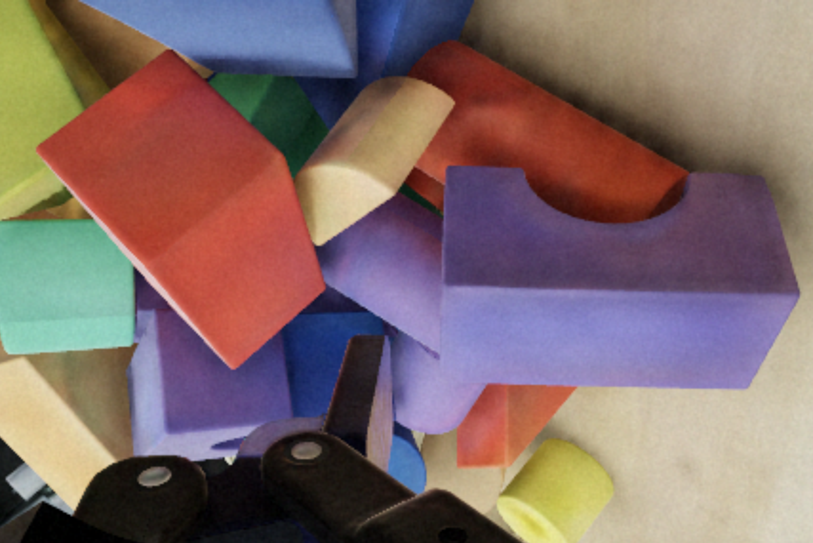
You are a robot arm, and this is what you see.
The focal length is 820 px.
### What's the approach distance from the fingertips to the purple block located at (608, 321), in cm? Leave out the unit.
2

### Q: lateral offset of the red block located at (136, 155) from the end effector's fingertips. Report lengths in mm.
97 left

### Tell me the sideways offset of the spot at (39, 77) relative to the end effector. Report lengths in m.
0.13 left

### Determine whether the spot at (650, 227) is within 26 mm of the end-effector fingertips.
nope

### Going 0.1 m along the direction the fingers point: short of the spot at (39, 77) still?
nope

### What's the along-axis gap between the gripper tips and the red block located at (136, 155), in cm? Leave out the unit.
2

